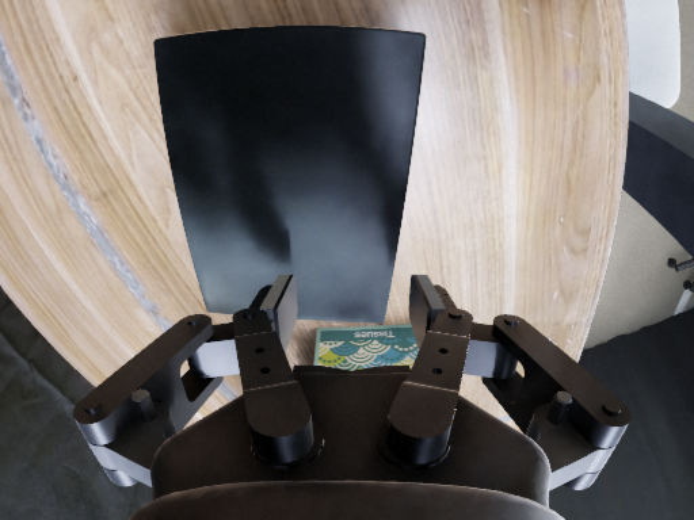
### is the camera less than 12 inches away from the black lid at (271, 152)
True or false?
True.

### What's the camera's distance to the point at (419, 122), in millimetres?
217 millimetres.

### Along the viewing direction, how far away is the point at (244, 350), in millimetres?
86 millimetres.

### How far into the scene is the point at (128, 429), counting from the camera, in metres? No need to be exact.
0.07 metres.

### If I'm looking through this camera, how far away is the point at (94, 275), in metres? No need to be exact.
0.30 metres.

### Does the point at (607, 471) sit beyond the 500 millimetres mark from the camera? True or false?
True.

